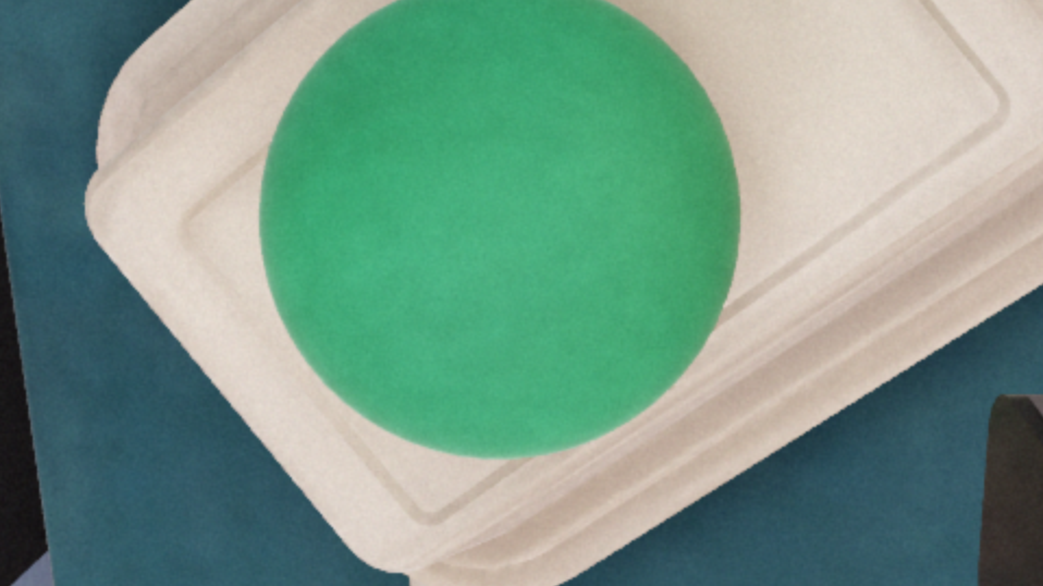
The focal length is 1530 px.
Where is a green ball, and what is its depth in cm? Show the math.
Pixel: (436, 229)
Edge pixels: (259, 217), (740, 217)
Apparent span = 740 - 259 = 481 px
True span ~ 5.8 cm
Distance = focal length * true span / apparent span = 1530 * 5.8 / 481 = 18.4 cm
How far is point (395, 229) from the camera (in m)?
0.170
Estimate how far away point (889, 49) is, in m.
0.210
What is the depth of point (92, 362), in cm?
32.2
